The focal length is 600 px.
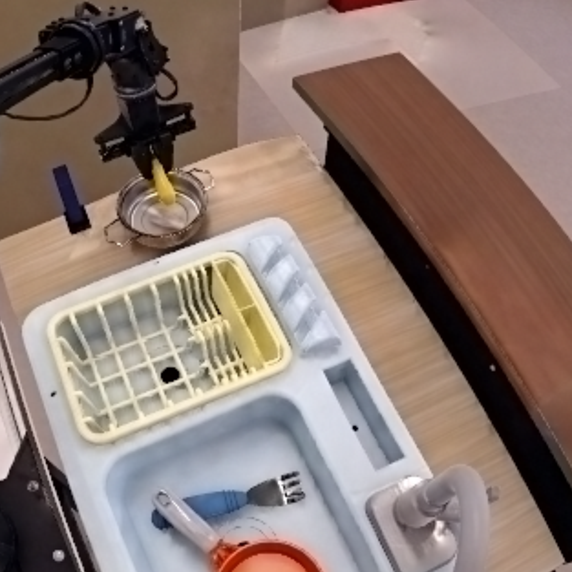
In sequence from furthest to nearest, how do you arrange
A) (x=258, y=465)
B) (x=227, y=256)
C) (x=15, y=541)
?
(x=227, y=256) → (x=258, y=465) → (x=15, y=541)

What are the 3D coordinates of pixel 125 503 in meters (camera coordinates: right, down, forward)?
(-0.136, 0.184, 0.474)

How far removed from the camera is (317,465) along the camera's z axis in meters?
0.479

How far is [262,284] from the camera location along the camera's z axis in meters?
0.535

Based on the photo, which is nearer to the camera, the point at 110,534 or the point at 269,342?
the point at 110,534

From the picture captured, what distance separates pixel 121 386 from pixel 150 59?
0.981ft

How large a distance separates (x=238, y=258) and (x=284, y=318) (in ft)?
0.236

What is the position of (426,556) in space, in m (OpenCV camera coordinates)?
(0.110, 0.198, 0.409)

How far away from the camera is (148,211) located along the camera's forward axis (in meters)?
0.679

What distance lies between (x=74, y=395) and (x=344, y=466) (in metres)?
0.226

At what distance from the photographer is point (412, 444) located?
46.4 centimetres

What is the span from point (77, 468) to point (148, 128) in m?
0.324

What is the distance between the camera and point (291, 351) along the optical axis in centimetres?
49.6

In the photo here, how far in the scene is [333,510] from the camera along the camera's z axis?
479 millimetres

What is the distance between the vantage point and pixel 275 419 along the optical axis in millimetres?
518

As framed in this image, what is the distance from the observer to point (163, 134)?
57.4 centimetres

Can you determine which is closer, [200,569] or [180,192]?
[200,569]

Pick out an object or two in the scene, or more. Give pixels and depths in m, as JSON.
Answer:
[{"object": "silver metal pot", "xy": [139, 212], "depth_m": 0.677}, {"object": "light blue toy sink", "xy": [348, 523], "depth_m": 0.451}, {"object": "yellow dish rack", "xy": [243, 298], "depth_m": 0.536}, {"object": "blue handled fork", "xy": [271, 496], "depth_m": 0.492}]
